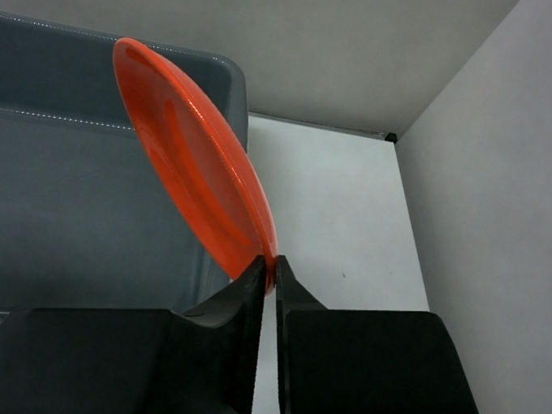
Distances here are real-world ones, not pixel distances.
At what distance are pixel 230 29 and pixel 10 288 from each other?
18.01 inches

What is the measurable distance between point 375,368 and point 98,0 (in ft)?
1.905

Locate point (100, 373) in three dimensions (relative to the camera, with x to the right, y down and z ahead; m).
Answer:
(-0.019, 0.018, 0.031)

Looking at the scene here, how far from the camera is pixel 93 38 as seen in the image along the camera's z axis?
0.385 metres

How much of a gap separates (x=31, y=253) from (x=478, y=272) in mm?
608

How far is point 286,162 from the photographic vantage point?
54.0 centimetres

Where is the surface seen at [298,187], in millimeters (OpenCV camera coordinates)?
(40, -35, 518)

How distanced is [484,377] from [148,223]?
516 millimetres

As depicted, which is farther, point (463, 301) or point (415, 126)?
point (415, 126)

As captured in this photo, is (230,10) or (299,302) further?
(230,10)

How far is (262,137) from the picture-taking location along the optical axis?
1.829ft

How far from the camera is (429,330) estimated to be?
35 mm

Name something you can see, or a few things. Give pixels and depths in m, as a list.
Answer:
- orange plate [230,196]: 0.164 m

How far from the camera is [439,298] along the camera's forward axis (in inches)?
19.19

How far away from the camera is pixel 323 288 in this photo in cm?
43.6

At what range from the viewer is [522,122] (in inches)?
15.21

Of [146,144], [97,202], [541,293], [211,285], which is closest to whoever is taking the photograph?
[146,144]

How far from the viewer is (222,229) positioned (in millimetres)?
219
